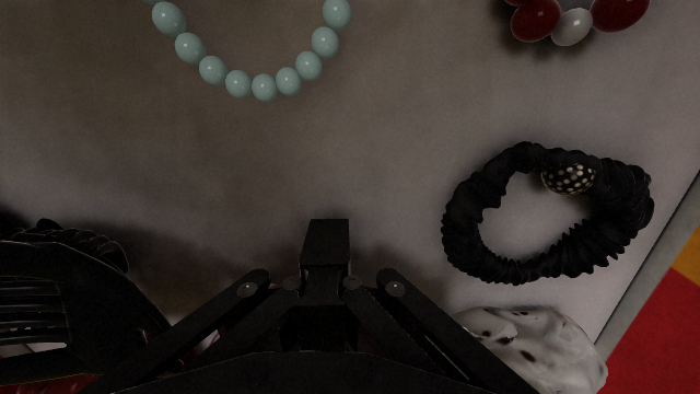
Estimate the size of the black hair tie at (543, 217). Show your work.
Physical size ~ 5.5 cm
Opposite edges: (448, 201), (637, 234)
Size in the image = sqrt((637 - 448)**2 + (234 - 201)**2) = 192 px
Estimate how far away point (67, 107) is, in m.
0.069
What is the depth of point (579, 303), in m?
0.108
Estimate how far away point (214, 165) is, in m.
0.078
